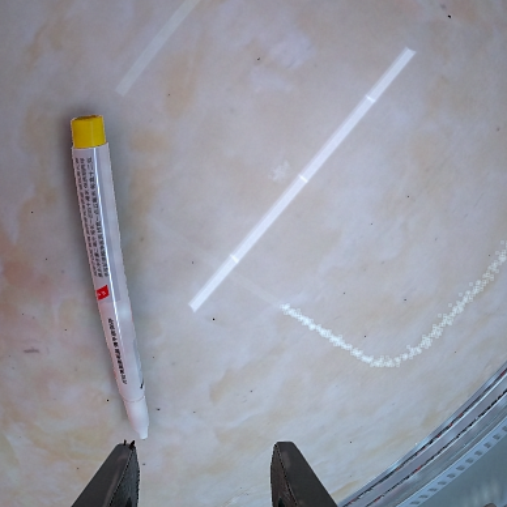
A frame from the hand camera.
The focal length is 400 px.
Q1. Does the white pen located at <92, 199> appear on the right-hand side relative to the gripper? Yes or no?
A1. no

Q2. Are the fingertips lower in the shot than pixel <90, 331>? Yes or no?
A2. yes

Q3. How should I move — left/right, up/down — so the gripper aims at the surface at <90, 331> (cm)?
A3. left 4 cm and up 1 cm

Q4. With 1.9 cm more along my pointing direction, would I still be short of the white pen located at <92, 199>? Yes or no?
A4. yes

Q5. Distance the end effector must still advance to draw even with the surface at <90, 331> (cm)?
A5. 5 cm

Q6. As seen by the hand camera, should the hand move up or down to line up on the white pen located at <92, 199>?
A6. up

